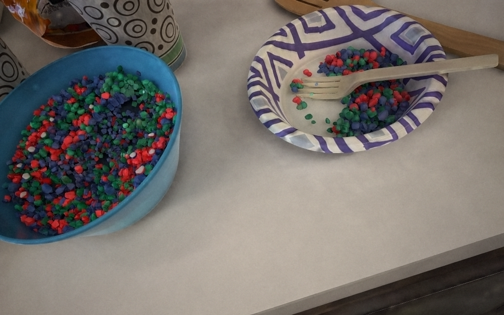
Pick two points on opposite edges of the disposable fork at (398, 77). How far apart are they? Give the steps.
Real span: about 14.7 cm
Edges: (299, 90), (496, 66)
Apparent span = sqrt((496 - 299)^2 + (90 - 66)^2) = 198 px
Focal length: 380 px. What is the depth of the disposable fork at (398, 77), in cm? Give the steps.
Distance = focal length * real span / apparent span = 380 * 14.7 / 198 = 28.2 cm
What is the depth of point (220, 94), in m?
0.365
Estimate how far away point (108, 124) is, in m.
0.328
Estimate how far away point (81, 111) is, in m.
0.334
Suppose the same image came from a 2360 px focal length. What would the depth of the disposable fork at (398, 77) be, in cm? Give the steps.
Distance = focal length * real span / apparent span = 2360 * 14.7 / 198 = 175.2 cm
